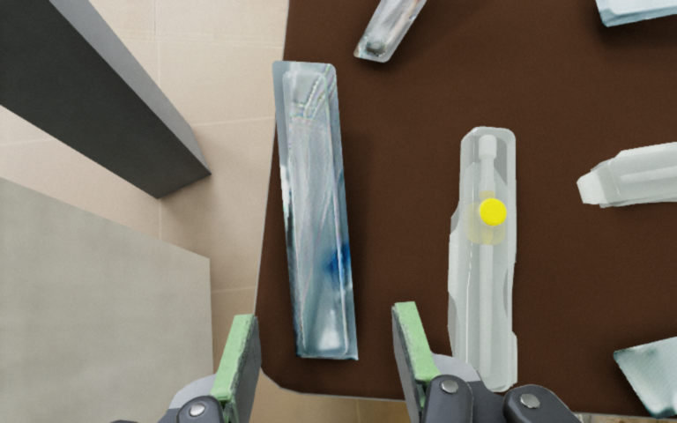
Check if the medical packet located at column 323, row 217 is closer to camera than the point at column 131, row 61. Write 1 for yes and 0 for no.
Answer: 1
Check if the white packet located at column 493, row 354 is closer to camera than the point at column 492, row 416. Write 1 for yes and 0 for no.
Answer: 0
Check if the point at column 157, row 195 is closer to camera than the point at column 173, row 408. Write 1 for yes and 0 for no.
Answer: 0
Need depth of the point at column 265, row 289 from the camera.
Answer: Maybe 18.4 cm.
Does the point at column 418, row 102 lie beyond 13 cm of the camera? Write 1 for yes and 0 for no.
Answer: 1
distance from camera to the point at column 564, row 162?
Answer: Close to 19.9 cm.
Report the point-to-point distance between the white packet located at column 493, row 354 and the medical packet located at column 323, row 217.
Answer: Looks like 9.1 cm.
